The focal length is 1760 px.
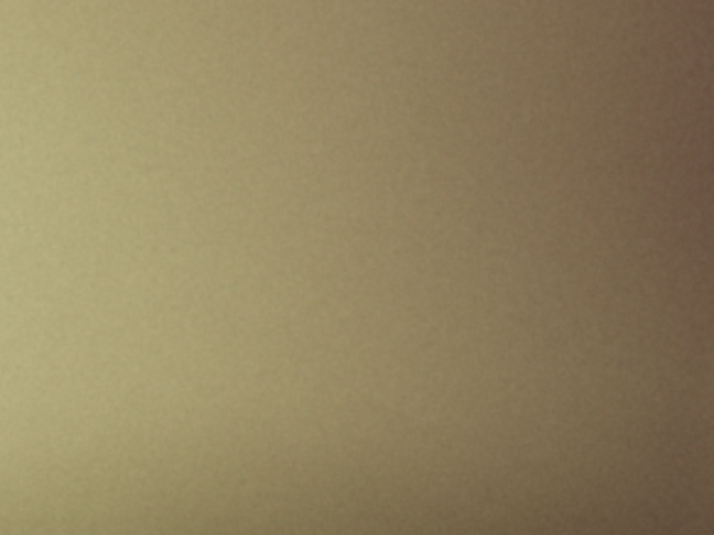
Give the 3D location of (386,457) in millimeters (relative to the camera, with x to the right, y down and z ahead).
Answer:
(2, 12, 116)

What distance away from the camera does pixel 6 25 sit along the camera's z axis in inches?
4.04

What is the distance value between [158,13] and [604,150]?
0.027 meters

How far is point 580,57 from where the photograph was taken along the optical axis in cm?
10.3

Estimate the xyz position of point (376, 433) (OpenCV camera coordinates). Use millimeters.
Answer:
(1, 11, 115)

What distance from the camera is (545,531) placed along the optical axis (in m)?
0.118

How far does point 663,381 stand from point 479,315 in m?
0.012

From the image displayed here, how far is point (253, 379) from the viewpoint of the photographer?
0.113 m

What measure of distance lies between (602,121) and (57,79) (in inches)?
1.26

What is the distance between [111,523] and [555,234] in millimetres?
37

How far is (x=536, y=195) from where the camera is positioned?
107 mm

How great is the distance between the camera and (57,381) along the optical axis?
11.4cm

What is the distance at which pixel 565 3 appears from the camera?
3.98 inches

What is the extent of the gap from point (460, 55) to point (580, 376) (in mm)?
23

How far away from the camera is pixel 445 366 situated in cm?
11.2

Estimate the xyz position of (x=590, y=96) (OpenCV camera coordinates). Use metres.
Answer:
(0.013, -0.010, 0.104)

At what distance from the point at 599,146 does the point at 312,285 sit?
0.019 metres

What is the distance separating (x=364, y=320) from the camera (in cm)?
11.1
